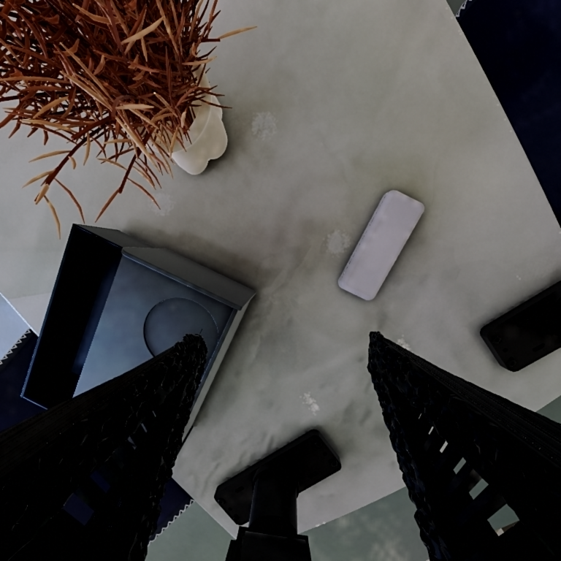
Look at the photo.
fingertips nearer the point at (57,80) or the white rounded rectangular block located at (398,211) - the point at (57,80)
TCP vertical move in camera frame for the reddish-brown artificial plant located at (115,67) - up
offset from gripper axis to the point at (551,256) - right by 34.0 cm, down by 1.1 cm
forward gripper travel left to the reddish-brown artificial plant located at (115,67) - 9.7 cm
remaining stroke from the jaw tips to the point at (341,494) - 5.6 cm
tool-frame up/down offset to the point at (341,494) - down by 37.3 cm
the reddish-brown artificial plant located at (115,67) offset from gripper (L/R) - left by 11.0 cm
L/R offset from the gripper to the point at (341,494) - right by 9.4 cm
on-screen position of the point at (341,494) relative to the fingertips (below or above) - below
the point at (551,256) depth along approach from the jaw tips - 17.2 cm
